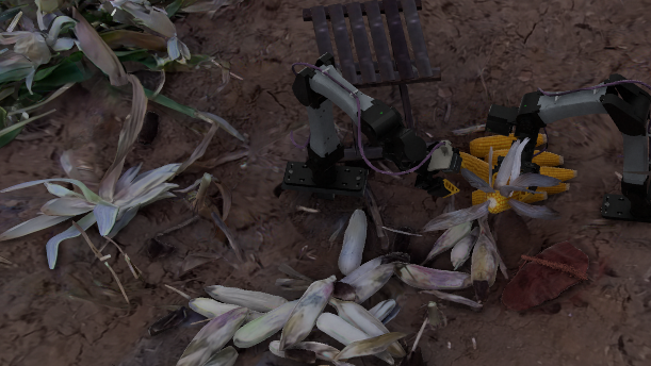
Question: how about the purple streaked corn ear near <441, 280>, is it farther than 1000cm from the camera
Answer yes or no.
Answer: no

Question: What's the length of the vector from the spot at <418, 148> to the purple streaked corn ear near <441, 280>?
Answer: ~50cm

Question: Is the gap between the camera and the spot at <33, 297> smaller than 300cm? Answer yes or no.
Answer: no

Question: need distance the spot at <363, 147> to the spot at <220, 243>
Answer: Somewhere around 46cm.

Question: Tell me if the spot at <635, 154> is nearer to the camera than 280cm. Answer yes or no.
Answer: no

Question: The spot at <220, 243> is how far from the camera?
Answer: Looks like 484cm.

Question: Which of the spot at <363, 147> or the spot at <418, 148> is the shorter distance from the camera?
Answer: The spot at <418, 148> is in front.

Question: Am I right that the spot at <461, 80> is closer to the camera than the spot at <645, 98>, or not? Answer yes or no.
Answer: no

